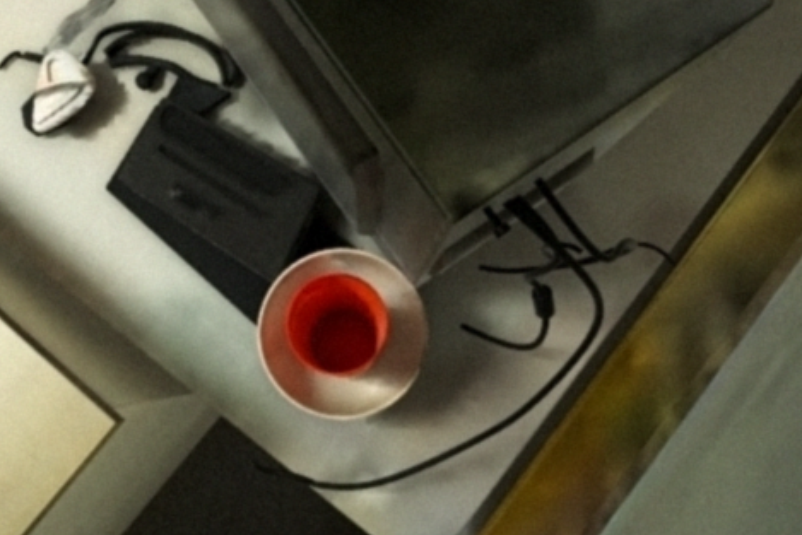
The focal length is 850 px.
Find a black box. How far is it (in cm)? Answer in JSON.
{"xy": [219, 176], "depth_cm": 79.5}
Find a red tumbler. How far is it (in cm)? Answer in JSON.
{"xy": [325, 335], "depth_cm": 79.9}
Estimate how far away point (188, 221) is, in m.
0.792
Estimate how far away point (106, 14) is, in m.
0.889
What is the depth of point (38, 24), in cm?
89.4
